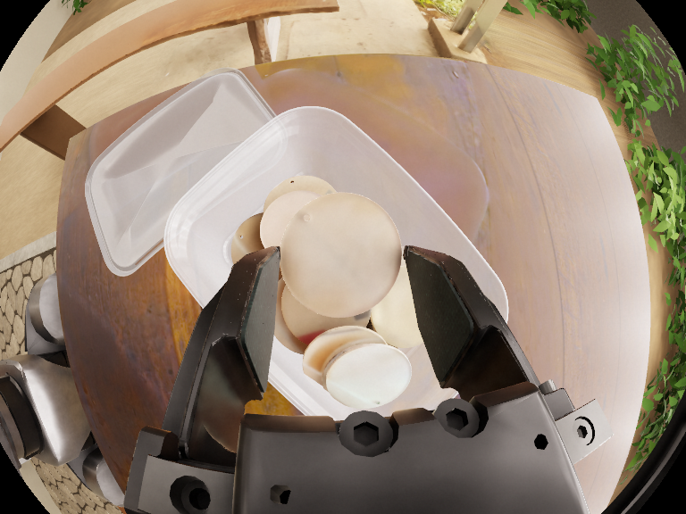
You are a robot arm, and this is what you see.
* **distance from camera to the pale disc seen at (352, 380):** 137mm
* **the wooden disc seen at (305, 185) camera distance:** 169mm
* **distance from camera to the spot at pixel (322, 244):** 101mm
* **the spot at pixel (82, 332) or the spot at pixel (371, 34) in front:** the spot at pixel (82, 332)
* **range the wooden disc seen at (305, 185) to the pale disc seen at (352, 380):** 122mm
